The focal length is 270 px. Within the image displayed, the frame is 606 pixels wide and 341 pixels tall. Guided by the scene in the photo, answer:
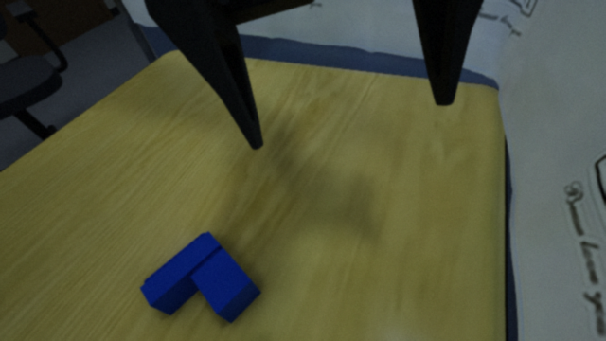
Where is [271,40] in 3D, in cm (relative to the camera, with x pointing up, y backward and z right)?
(25.3, -52.8, -6.2)

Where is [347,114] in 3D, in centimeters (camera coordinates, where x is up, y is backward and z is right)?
(7.5, -36.2, 6.0)

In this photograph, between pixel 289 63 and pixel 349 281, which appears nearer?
pixel 349 281

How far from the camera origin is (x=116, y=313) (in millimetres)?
232

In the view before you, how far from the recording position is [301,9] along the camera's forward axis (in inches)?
17.12

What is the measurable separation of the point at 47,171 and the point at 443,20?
476mm

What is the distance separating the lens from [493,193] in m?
0.260

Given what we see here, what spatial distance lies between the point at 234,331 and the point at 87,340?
0.402ft

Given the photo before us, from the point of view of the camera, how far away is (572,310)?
0.468ft

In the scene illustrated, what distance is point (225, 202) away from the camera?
29.3 cm

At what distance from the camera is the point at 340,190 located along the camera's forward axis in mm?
284

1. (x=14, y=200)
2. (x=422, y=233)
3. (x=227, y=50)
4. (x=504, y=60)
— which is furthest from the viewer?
(x=14, y=200)

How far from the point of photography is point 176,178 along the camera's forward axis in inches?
12.80

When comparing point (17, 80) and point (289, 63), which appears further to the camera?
point (17, 80)

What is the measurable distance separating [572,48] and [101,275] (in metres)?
0.431

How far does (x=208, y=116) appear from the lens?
0.397 meters

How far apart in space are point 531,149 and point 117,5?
2.684 feet
